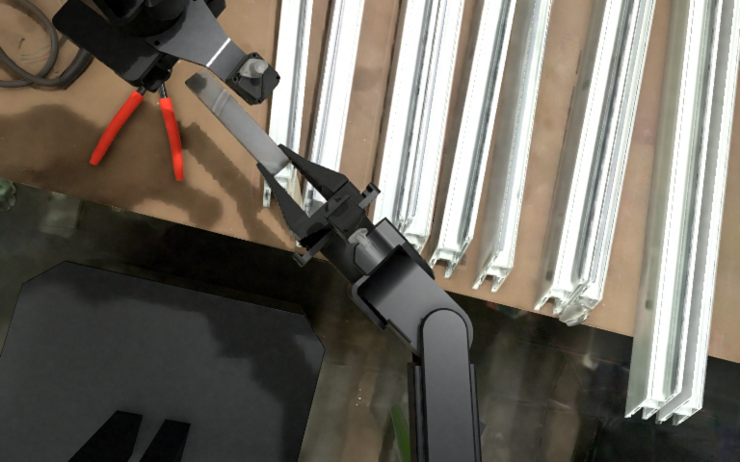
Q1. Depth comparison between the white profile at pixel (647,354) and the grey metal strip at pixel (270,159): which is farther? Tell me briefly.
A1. The white profile, by depth.

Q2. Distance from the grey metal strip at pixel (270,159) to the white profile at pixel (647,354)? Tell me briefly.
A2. Straight line: 21.3 inches.

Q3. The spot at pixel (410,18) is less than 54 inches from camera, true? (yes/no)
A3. yes

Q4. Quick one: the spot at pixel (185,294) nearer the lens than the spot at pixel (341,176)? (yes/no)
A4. no

